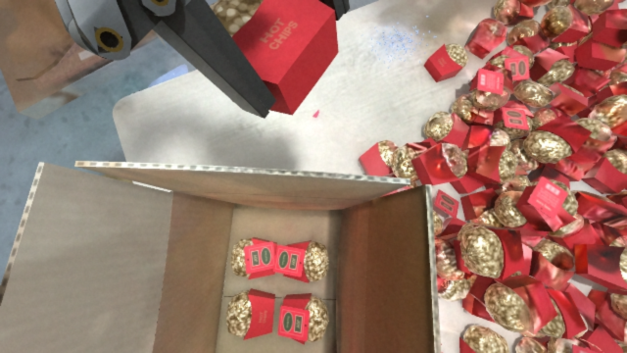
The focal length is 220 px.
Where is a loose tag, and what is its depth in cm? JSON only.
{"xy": [493, 81], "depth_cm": 45.3}
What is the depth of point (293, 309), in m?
0.399
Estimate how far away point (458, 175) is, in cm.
38.9
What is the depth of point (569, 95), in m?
0.473
